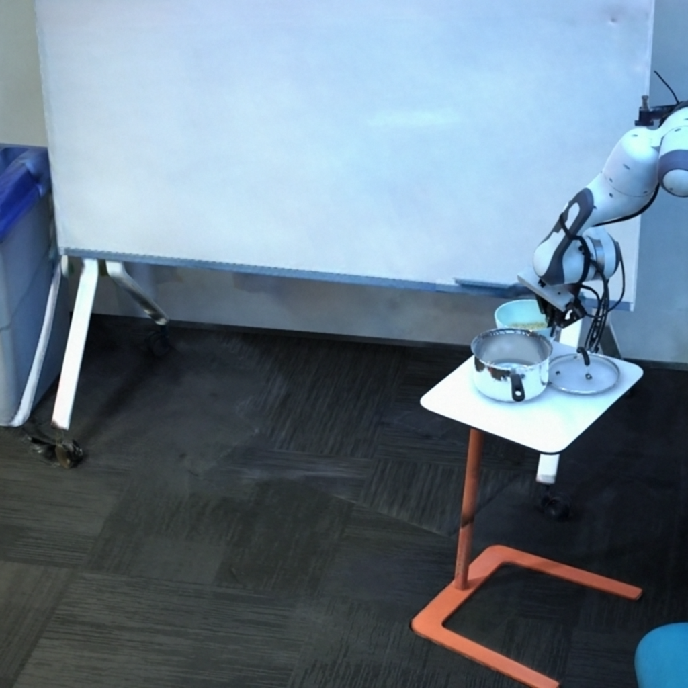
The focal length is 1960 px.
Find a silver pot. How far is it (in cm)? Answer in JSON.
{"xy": [524, 367], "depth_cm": 415.4}
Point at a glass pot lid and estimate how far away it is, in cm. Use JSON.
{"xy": [596, 376], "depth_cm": 426.4}
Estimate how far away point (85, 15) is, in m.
4.910
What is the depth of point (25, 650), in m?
4.521
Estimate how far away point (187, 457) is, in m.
5.216
